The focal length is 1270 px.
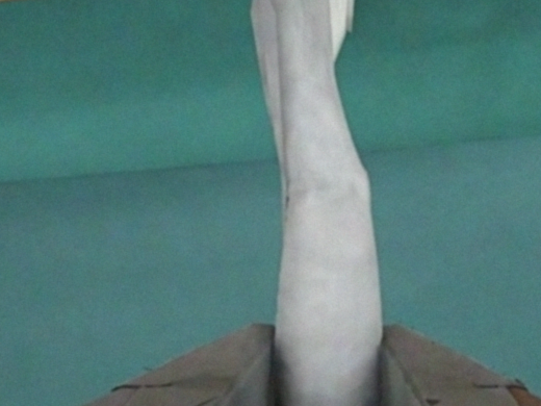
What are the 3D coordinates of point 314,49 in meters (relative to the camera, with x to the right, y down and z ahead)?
(0.006, -0.020, 0.167)

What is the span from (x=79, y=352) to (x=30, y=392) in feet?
0.086

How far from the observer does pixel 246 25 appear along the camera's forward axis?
52.0 centimetres

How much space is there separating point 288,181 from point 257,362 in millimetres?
26

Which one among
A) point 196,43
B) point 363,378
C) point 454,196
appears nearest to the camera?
point 363,378

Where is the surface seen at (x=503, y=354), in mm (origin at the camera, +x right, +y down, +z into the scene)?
(90, 59, 490)

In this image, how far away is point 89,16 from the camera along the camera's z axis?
1.624 feet

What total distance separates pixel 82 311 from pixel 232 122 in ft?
0.367

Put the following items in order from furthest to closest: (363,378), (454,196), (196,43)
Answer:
(454,196) > (196,43) > (363,378)

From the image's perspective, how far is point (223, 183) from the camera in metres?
0.537

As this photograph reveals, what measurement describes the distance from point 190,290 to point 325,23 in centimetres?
32.3

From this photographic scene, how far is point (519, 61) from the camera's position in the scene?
57.8 cm

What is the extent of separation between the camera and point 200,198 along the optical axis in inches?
20.80

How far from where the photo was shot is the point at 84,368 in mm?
457

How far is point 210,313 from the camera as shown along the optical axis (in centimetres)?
48.8

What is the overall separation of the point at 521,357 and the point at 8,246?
202mm

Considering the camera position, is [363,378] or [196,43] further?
[196,43]

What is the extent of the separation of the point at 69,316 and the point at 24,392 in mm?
40

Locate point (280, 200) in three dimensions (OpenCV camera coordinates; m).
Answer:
(0.004, -0.001, 0.536)

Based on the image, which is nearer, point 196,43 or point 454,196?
point 196,43

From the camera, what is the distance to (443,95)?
573mm

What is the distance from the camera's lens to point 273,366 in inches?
6.17
